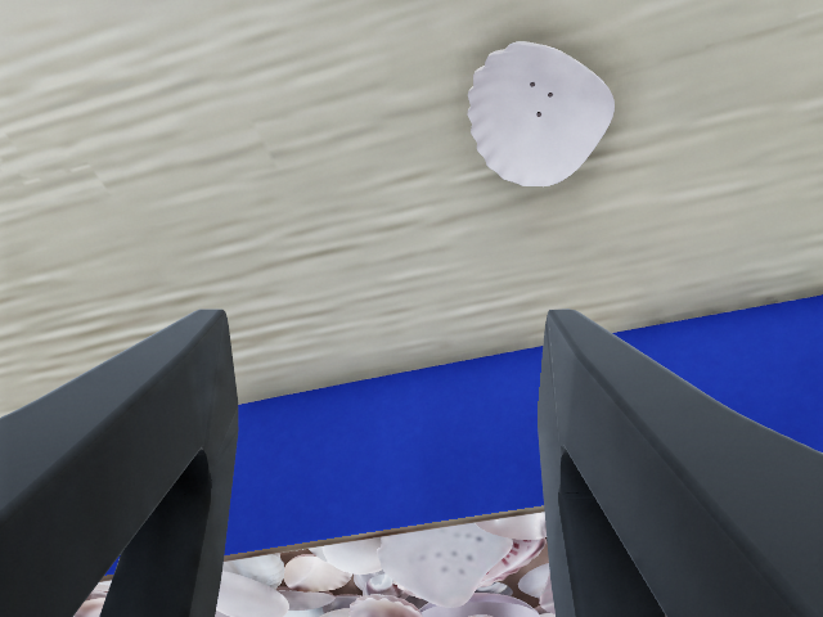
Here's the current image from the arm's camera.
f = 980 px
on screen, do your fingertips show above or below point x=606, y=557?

Above

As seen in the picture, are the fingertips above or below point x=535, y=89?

Below

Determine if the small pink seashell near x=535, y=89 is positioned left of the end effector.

No

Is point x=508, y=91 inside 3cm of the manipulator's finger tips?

No

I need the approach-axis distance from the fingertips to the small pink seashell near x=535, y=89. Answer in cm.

7.7

